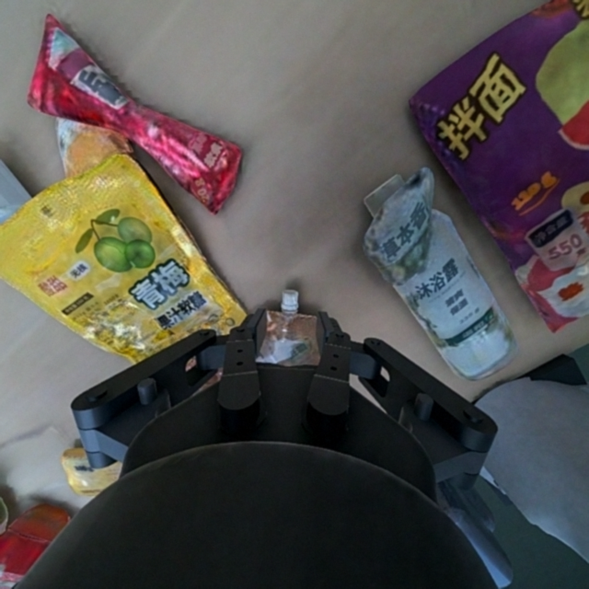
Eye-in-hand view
nearer item, the red snack packet at (202, 173) vs the spot at (181, 321) ... the red snack packet at (202, 173)
more distant of the spot at (384, 315) / the shower gel bottle at (419, 249) ... the spot at (384, 315)
viewer distance to the spot at (379, 184) ... 199 mm
